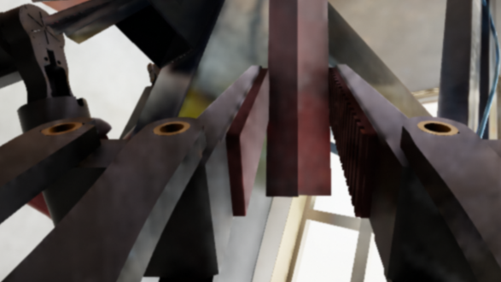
The gap between the jaw tips and the long metal strip at <278, 9> is about 4.0 cm.
Straight-line range from the fingertips to the spot at <8, 29>: 42.0 cm.
Only counting the approach direction, the spot at <160, 26> is forward of the fingertip plane by 12.2 cm.
